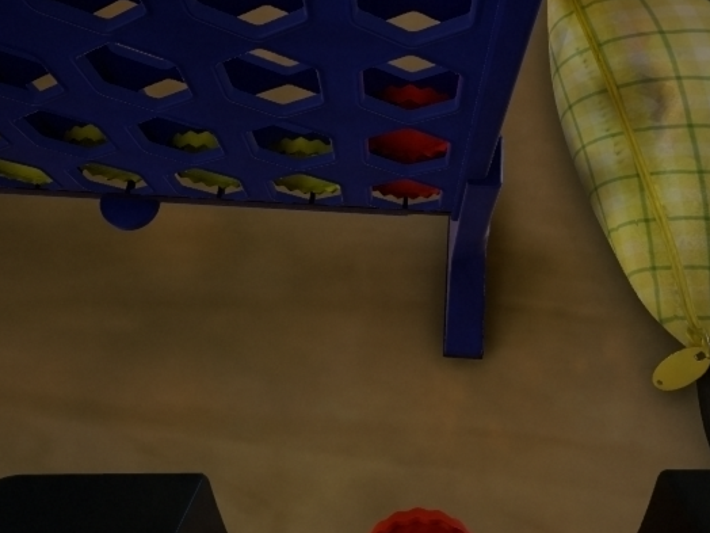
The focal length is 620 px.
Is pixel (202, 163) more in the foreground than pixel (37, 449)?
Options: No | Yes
Yes
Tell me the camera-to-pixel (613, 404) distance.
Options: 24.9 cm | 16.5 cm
24.9 cm
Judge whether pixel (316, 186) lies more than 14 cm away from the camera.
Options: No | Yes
Yes
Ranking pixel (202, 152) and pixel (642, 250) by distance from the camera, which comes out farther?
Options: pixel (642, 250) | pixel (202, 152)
pixel (642, 250)
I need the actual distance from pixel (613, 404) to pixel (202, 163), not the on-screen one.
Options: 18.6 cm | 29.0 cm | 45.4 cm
18.6 cm
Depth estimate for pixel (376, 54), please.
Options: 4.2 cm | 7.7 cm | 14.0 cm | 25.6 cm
14.0 cm
